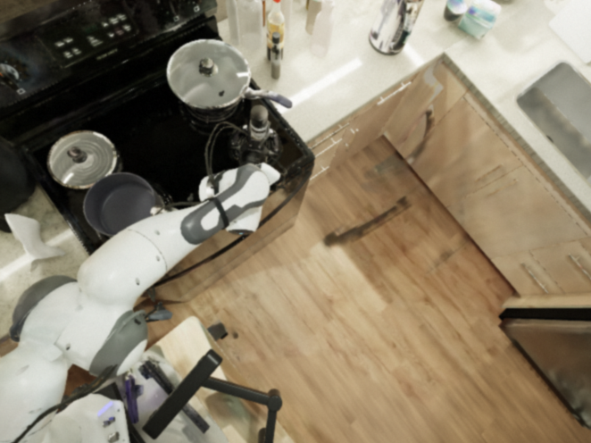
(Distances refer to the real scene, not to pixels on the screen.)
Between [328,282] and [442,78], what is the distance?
4.032ft

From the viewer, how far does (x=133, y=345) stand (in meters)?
0.543

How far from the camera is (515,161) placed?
1.414 m

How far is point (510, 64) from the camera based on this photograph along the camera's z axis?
1388 mm

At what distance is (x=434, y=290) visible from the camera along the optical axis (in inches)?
77.86

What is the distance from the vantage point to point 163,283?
3.421ft

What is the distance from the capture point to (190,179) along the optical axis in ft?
3.499

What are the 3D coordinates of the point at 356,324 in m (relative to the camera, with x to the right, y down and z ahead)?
(0.366, 0.614, 1.882)

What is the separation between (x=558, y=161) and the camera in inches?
50.45

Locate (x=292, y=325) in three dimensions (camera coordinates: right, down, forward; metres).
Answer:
(-0.015, 0.603, 1.850)

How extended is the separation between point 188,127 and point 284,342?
49.82 inches

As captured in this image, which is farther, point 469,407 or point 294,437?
point 469,407

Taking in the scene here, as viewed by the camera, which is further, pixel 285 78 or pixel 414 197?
pixel 414 197

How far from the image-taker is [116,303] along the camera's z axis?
0.541 meters

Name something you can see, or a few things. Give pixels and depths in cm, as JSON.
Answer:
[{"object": "drawer", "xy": [573, 264], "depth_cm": 146.6}, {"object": "door", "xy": [466, 159], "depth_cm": 164.3}]

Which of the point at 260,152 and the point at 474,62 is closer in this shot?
the point at 260,152

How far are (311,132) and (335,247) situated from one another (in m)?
0.947

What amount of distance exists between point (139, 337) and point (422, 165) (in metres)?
1.831
